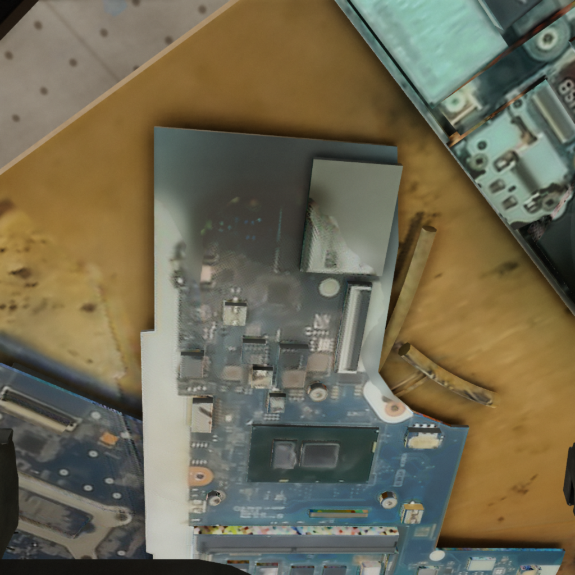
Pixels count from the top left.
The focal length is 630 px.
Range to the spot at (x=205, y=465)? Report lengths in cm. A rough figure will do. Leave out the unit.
21

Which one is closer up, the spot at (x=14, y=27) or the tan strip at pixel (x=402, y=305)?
tan strip at pixel (x=402, y=305)

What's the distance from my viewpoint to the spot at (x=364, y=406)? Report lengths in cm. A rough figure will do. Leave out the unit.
21

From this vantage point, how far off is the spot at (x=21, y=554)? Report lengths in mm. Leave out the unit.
236

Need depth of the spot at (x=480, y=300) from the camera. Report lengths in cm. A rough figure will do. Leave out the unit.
19

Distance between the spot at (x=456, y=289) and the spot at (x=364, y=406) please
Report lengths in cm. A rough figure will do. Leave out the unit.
5

